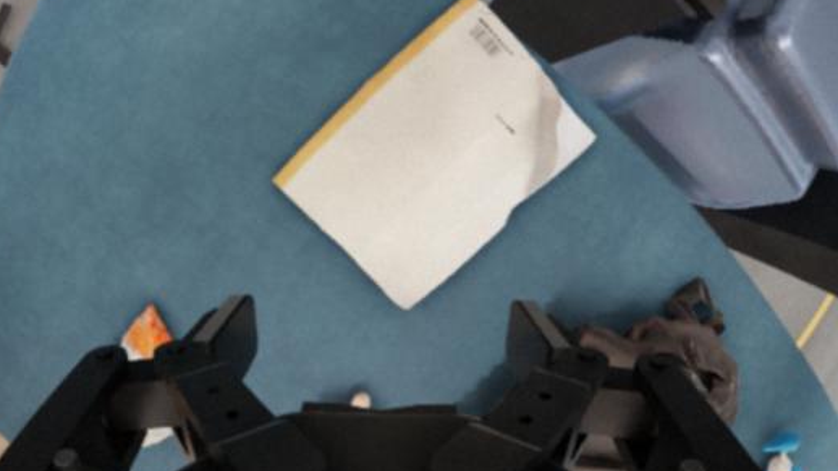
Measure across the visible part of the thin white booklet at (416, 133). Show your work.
True span ≈ 14.8 cm
Edge pixels: (367, 81), (503, 224)
Span in pixels = √((503 - 367)² + (224 - 81)²) = 197 px
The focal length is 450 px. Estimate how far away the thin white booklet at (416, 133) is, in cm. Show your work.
Distance = focal length · true span / span in pixels = 450 · 14.8 / 197 = 33.8 cm
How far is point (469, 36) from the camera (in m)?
0.302
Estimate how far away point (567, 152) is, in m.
0.323
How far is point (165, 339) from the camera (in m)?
0.355
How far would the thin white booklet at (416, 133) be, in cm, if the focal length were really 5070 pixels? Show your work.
Distance = focal length · true span / span in pixels = 5070 · 14.8 / 197 = 380.9 cm
